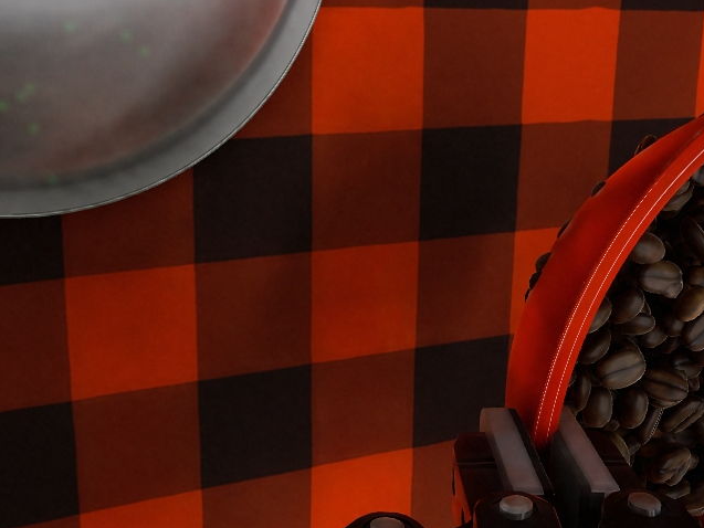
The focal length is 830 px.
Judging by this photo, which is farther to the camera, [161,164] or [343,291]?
[343,291]

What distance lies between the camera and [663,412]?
0.204 meters

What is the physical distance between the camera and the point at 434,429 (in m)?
0.318

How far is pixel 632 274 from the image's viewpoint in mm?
189

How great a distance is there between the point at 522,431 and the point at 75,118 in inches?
4.99

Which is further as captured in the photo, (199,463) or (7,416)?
(199,463)

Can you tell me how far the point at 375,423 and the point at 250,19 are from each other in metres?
0.158

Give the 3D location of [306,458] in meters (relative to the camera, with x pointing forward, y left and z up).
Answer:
(0.300, 0.016, -0.070)

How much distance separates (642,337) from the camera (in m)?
0.194

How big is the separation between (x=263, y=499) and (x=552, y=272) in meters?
0.165

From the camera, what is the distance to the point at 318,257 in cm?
28.6

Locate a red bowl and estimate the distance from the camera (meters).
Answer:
(545, 382), 0.149 meters

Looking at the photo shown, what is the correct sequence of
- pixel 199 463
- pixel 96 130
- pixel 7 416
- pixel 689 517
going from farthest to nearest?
pixel 199 463 → pixel 7 416 → pixel 96 130 → pixel 689 517

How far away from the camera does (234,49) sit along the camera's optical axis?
219 mm

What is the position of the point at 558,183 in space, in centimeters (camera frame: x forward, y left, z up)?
(31.5, -7.8, 3.0)

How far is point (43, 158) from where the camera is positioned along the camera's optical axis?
0.218 metres

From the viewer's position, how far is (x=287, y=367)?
290 mm

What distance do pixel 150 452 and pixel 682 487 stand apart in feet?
0.544
